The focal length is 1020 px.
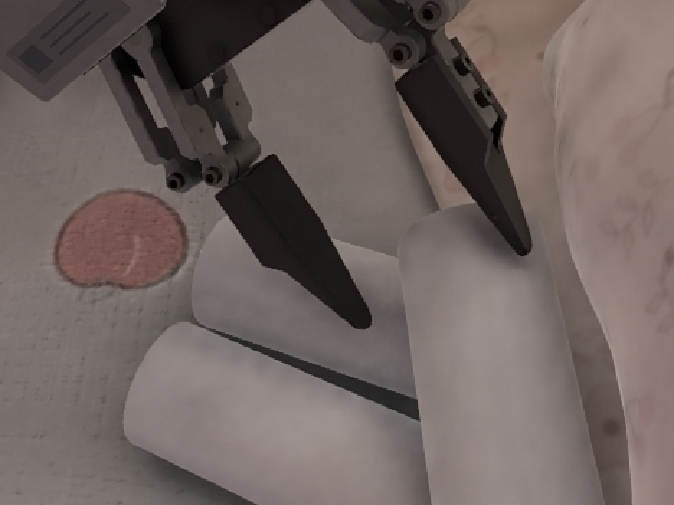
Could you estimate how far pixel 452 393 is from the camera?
0.888ft

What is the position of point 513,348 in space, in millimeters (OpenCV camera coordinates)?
(46, 25, 271)

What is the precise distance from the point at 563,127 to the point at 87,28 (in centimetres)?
14.2

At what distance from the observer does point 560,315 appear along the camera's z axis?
0.949ft

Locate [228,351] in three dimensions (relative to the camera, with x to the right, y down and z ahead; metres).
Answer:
(-0.034, 0.032, 0.323)

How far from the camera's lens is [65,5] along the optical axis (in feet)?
0.702

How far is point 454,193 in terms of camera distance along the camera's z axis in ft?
1.314

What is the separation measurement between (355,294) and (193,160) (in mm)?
64

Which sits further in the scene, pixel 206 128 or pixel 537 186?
pixel 537 186

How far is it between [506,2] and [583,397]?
19.8 centimetres

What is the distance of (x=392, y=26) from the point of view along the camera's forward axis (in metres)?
0.258

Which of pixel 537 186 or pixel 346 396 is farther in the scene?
pixel 537 186

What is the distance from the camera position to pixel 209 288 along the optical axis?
35.4 centimetres

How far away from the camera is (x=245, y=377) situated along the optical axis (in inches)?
12.39

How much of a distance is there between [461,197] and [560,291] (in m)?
0.070

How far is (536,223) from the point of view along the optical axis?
300 millimetres

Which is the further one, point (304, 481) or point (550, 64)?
point (550, 64)
